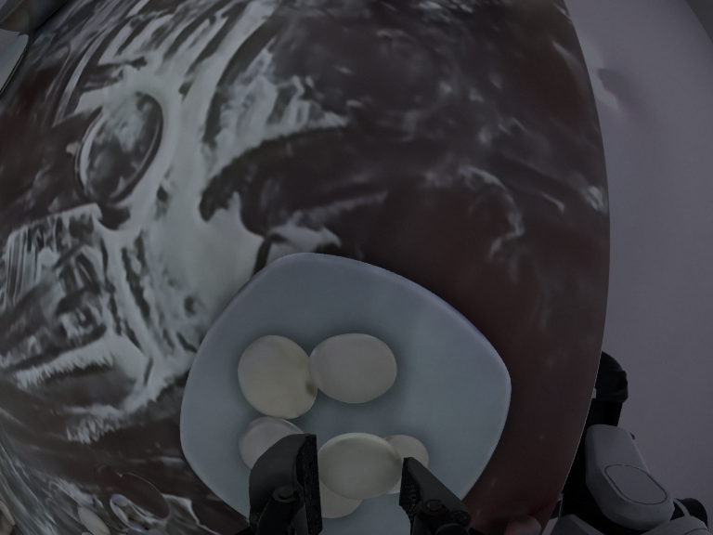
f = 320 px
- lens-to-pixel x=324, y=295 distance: 0.174 m
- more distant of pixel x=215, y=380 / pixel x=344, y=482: pixel x=215, y=380
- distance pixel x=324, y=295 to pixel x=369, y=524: 0.154 m
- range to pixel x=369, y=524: 0.157 m
